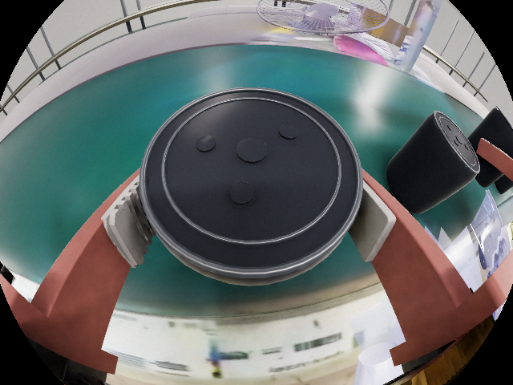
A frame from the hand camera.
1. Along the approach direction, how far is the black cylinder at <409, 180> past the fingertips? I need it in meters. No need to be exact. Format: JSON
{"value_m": 0.04}
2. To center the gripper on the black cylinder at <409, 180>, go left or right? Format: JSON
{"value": "right"}
